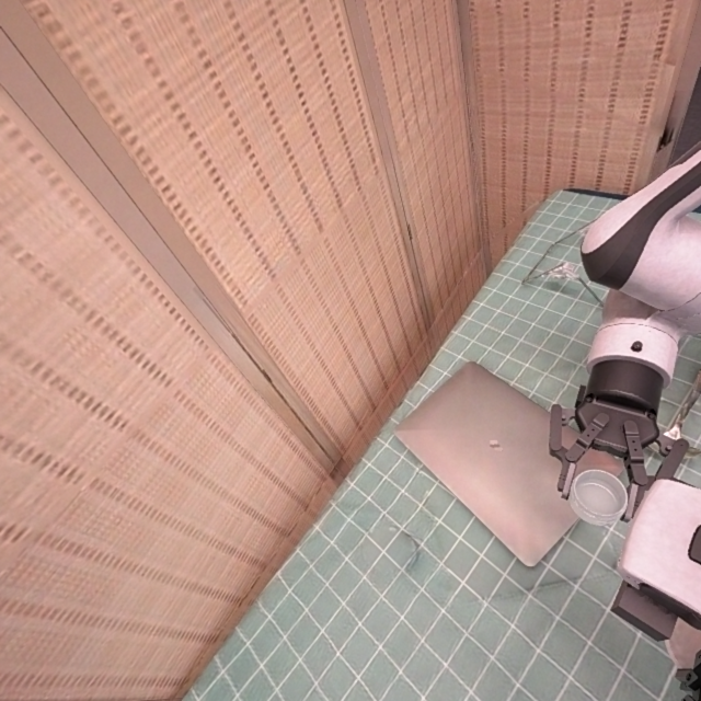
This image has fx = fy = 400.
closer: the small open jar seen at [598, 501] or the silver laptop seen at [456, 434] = the small open jar
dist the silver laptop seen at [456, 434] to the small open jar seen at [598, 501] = 28 centimeters
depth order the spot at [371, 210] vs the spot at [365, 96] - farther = the spot at [371, 210]
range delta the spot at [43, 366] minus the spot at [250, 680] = -21 centimeters
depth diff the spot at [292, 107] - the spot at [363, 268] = -24 centimeters
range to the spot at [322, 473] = 86 centimeters
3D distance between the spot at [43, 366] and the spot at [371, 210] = 57 centimeters
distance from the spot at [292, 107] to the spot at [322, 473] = 67 centimeters
